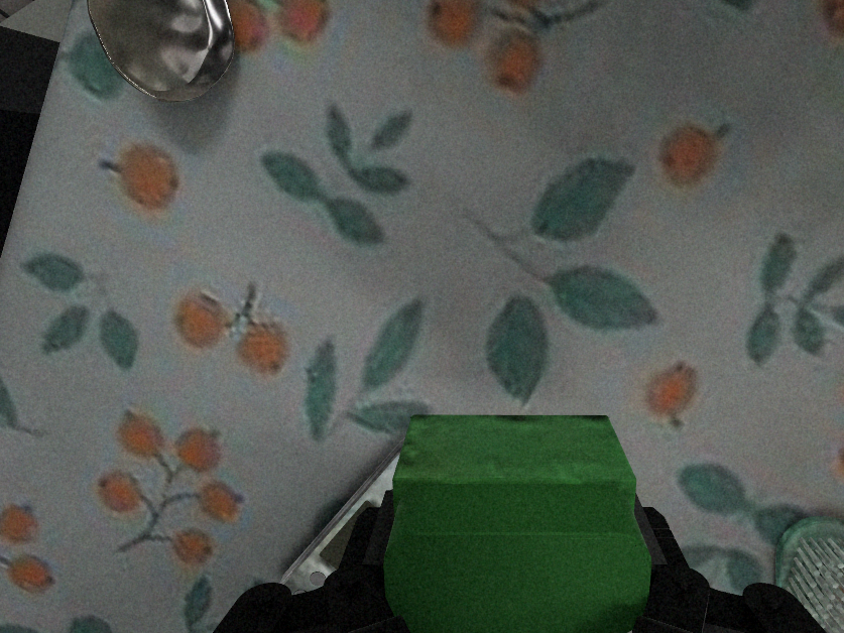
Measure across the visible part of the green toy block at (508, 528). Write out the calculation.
Actual size ≈ 5.6 cm
Edge pixels: (392, 528), (640, 530)
Apparent size = sqrt((640 - 392)^2 + (530 - 528)^2) = 248 px
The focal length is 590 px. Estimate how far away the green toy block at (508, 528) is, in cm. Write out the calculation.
Depth = focal length * actual size / apparent size = 590 * 5.6 / 248 = 13.3 cm
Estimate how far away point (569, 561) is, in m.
0.130
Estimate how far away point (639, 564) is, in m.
0.131
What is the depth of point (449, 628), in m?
0.136
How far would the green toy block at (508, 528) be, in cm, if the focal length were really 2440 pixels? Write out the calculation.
Depth = focal length * actual size / apparent size = 2440 * 5.6 / 248 = 55.1 cm
